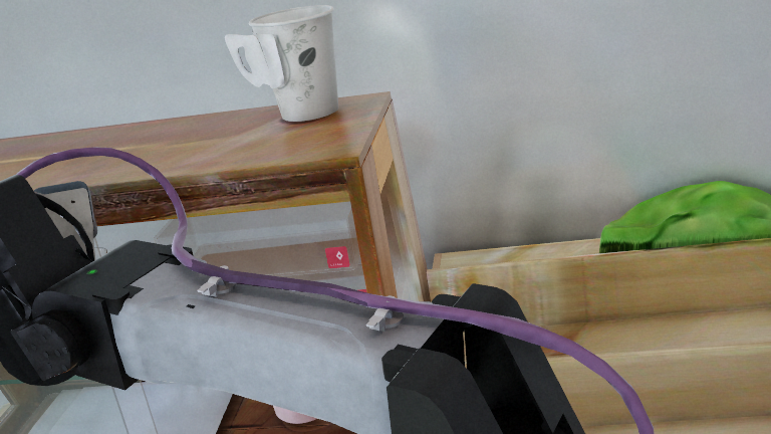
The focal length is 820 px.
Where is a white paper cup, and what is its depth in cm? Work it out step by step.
Pixel: (296, 68)
Edge pixels: (278, 11), (283, 119)
Apparent size = √((283 − 278)² + (119 − 11)²) = 108 px
True size ≈ 10.3 cm
Depth = focal length × true size / apparent size = 820 × 10.3 / 108 = 78.2 cm
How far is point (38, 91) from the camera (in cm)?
97.6
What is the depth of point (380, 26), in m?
0.898
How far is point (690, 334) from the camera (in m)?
0.853
